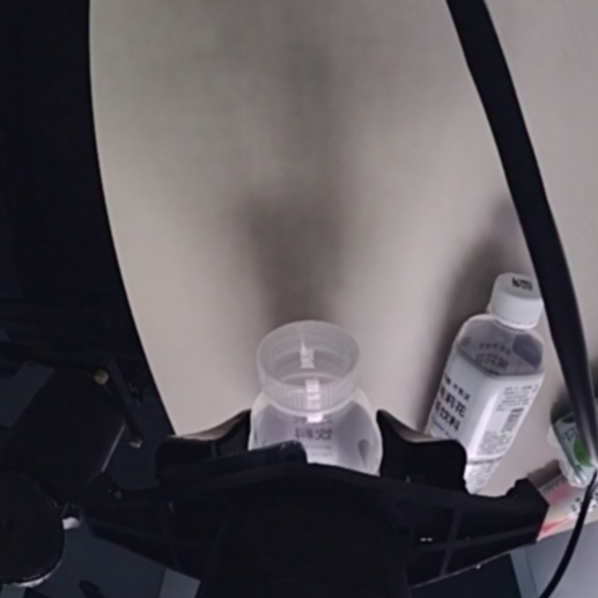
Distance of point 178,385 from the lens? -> About 0.264m
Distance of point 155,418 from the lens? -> About 1.463m
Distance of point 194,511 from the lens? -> About 0.101m
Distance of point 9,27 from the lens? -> About 0.163m
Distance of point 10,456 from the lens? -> About 0.153m
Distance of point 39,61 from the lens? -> About 0.196m
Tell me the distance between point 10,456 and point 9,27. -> About 0.306m
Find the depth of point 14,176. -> About 0.227m
